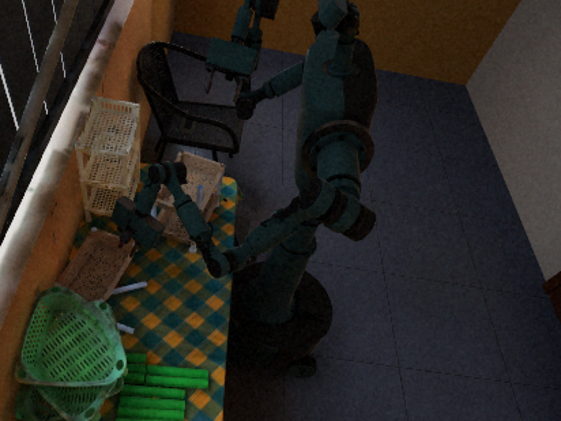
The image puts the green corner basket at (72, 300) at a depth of 1.1 m.
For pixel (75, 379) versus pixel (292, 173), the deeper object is pixel (292, 173).
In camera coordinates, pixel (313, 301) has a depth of 1.9 m.
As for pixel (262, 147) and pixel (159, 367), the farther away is pixel (262, 147).
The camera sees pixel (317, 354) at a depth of 2.0 m.
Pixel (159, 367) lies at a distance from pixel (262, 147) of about 2.2 m.
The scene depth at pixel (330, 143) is 1.1 m.
